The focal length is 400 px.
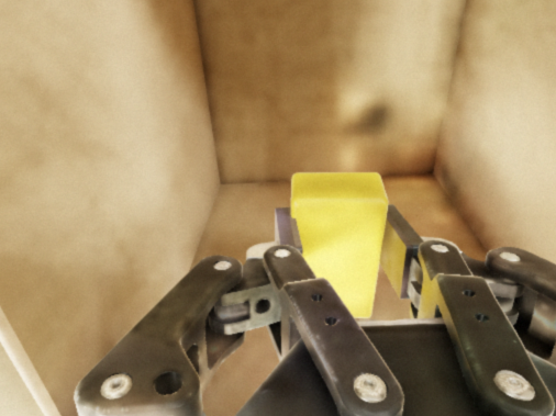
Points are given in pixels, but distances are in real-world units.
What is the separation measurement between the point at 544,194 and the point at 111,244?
0.209 m

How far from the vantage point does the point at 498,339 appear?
0.084m

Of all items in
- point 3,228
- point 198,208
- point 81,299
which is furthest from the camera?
point 198,208

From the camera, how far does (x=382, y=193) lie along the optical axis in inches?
5.95

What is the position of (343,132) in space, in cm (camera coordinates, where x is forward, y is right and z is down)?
(34.6, 5.5, -6.5)

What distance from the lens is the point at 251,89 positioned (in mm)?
328

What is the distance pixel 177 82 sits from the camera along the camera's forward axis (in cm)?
25.8

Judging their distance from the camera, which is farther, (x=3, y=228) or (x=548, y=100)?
(x=548, y=100)

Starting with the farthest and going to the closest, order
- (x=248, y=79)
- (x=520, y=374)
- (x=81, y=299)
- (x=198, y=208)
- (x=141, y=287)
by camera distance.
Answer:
(x=248, y=79)
(x=198, y=208)
(x=141, y=287)
(x=81, y=299)
(x=520, y=374)

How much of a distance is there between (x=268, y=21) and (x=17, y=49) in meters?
0.220

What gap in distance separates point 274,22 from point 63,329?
254 mm

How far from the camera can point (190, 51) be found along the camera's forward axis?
0.286 metres

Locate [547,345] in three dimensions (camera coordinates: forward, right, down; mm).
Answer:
(120, 76, 39)

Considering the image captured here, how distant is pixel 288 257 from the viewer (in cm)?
12.1

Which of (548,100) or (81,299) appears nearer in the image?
(81,299)

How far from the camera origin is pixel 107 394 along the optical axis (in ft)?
0.244

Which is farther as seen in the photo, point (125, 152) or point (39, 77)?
point (125, 152)

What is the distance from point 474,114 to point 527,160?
71mm

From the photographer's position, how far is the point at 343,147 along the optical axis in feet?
1.159

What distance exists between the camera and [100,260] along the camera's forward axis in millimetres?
159

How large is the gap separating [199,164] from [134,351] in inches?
9.19

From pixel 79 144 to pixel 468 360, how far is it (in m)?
0.137

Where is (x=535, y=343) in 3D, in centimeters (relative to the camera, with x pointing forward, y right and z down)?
(12.1, 7.4, 3.9)
